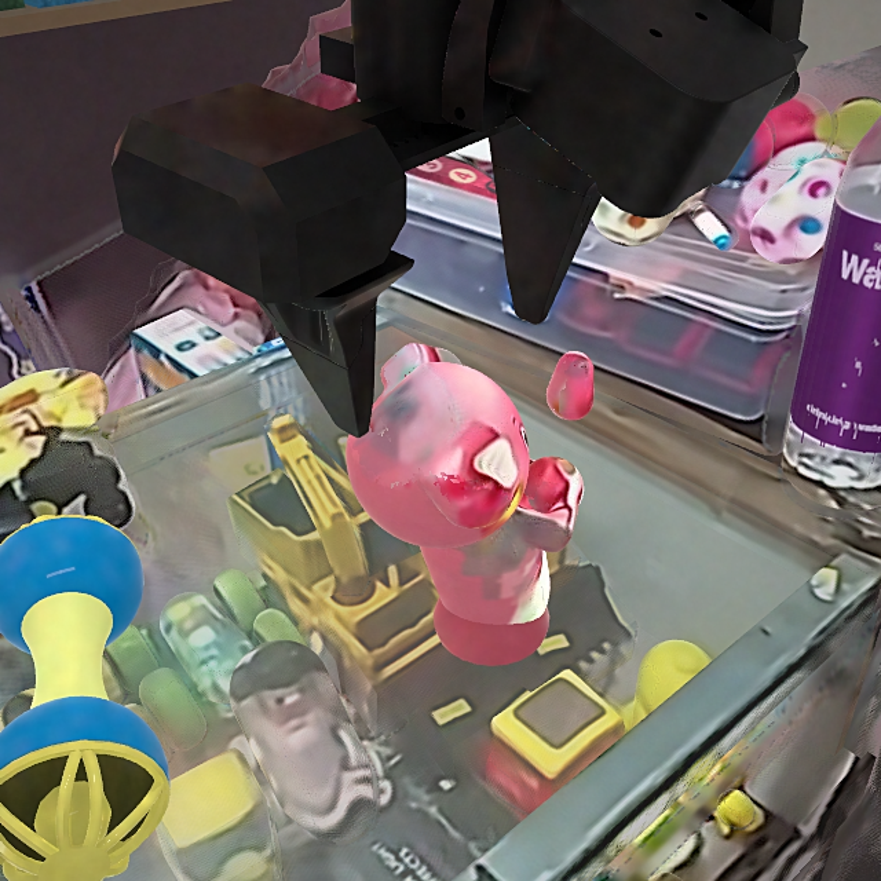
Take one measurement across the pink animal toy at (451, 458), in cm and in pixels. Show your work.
Physical size ≈ 13.6 cm
Edge pixels: (392, 356), (549, 624)
Size in the image = √((549 - 392)² + (624 - 356)²) = 311 px
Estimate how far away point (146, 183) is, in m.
0.215
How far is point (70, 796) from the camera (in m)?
0.301
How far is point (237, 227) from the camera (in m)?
0.200
